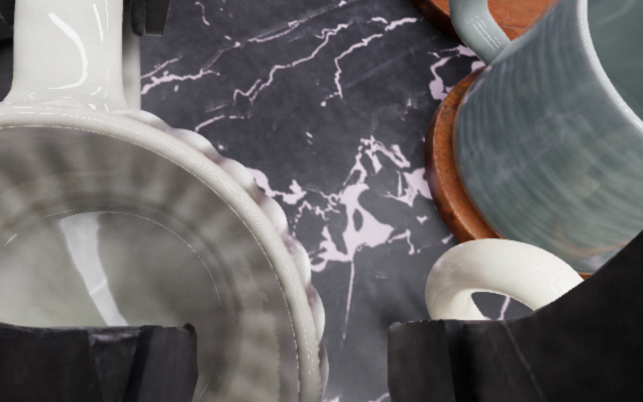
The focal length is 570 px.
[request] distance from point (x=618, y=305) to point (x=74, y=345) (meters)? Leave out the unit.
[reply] 0.06
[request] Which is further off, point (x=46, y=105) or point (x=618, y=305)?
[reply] point (x=46, y=105)
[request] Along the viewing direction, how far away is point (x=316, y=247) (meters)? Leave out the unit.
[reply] 0.23
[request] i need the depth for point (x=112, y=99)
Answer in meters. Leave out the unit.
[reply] 0.10
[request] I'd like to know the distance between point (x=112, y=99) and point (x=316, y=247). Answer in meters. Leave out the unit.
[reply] 0.14
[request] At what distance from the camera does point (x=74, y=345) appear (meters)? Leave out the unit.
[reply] 0.07
